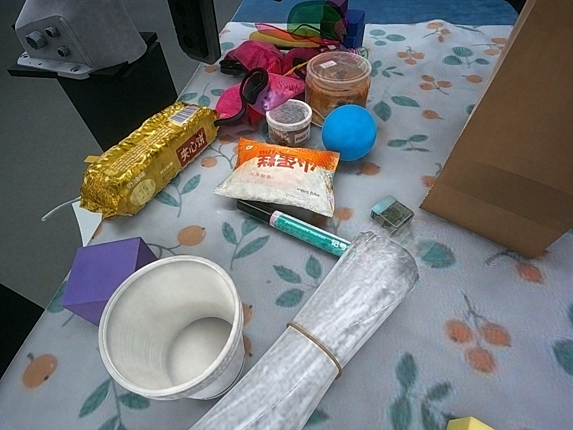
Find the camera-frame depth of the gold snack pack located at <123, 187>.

30.4cm

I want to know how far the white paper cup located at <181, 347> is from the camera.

22.9cm

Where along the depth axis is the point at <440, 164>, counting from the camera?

36.7cm

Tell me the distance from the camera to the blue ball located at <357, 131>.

32.8cm

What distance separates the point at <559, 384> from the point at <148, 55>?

72.2cm

